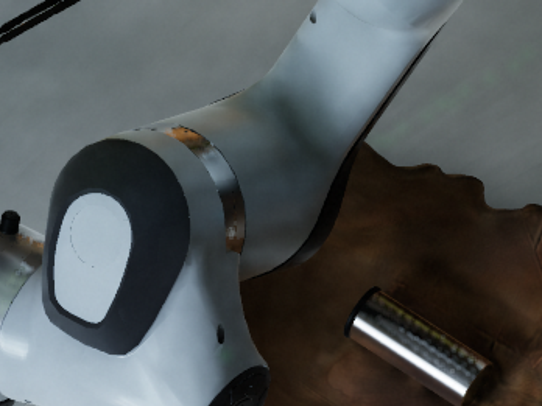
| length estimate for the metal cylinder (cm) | 9 |
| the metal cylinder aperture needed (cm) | 3 |
